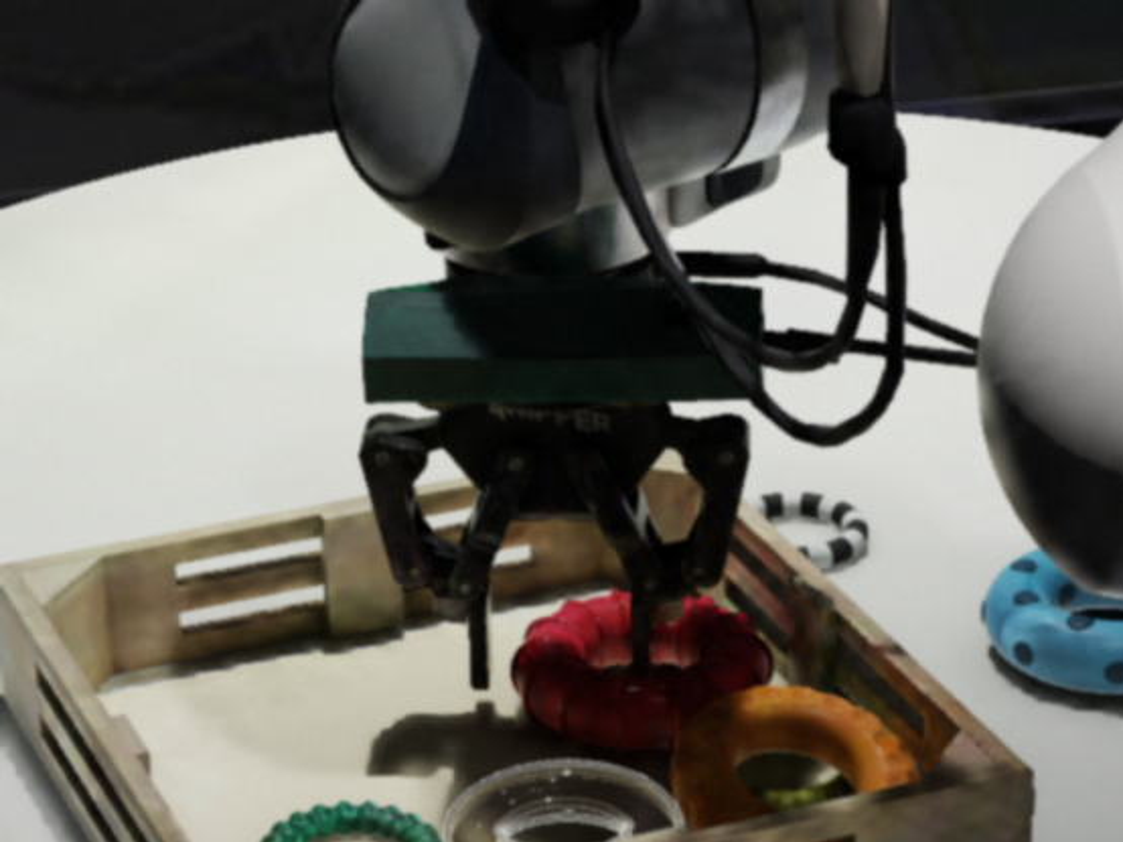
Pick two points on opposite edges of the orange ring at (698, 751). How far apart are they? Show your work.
True span ≈ 8.1 cm
Opposite edges: (671, 771), (883, 723)
Span in the image = √((883 - 671)² + (771 - 723)²) = 217 px
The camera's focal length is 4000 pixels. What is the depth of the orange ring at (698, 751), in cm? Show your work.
Depth = focal length · true span / span in the image = 4000 · 8.1 / 217 = 149.3 cm
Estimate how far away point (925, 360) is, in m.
1.342
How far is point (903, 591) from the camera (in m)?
1.595
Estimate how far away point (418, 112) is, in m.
1.224
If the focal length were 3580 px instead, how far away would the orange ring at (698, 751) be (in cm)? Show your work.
Depth = focal length · true span / span in the image = 3580 · 8.1 / 217 = 133.6 cm
